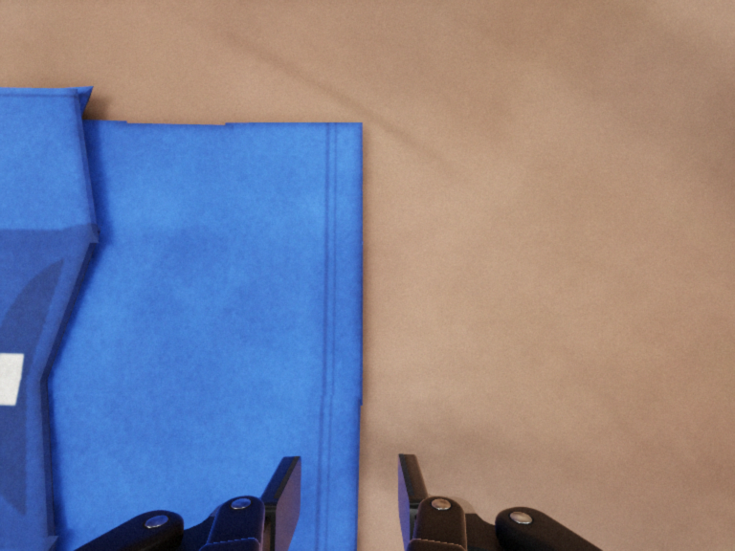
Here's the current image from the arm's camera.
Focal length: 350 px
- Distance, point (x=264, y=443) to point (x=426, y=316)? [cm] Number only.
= 10
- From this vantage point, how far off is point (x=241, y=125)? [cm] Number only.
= 20
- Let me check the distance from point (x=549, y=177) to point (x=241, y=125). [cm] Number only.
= 17
